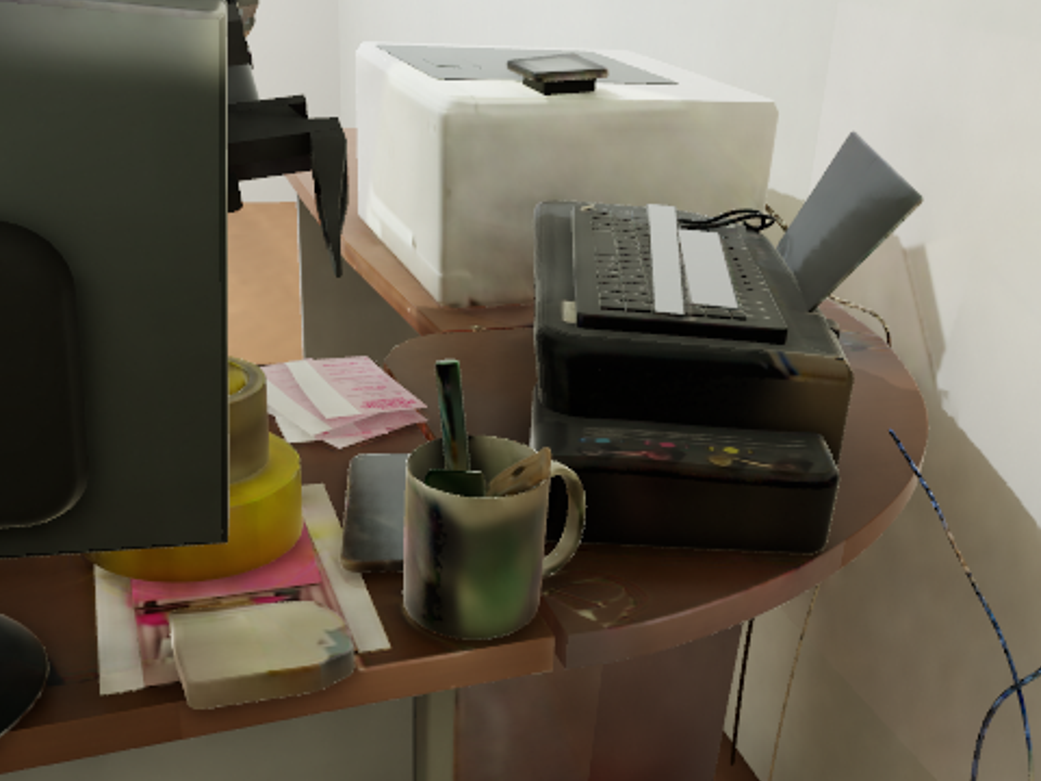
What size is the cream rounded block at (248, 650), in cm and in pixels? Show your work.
True span: about 8.9 cm
Edge pixels: (175, 661), (350, 636)
Apparent span = sqrt((350 - 175)^2 + (661 - 636)^2) = 177 px
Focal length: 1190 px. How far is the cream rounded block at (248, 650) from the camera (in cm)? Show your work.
Depth = focal length * true span / apparent span = 1190 * 8.9 / 177 = 59.8 cm
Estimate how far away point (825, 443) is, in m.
0.821
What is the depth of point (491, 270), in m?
1.193
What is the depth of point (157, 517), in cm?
60.1
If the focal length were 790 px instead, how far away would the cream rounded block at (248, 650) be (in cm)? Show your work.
Depth = focal length * true span / apparent span = 790 * 8.9 / 177 = 39.7 cm
